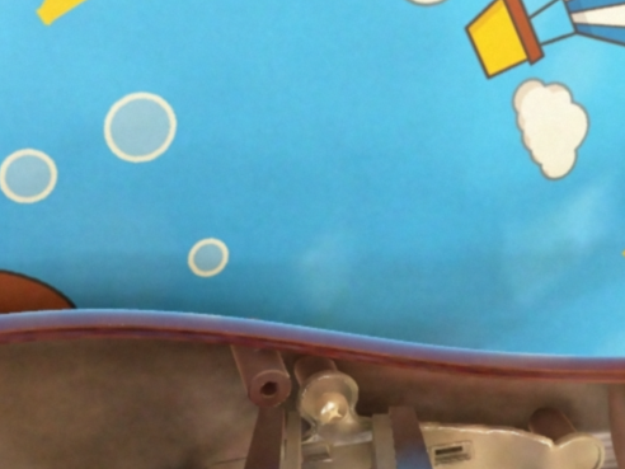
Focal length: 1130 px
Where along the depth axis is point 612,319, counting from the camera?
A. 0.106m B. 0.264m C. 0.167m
B. 0.264m

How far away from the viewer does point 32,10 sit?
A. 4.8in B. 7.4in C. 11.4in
B. 7.4in

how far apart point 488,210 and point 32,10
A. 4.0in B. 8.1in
A. 4.0in

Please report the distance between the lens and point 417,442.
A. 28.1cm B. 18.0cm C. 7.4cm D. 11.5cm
B. 18.0cm

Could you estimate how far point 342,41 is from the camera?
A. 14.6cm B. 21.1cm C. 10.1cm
B. 21.1cm

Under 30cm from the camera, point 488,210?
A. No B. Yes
B. Yes

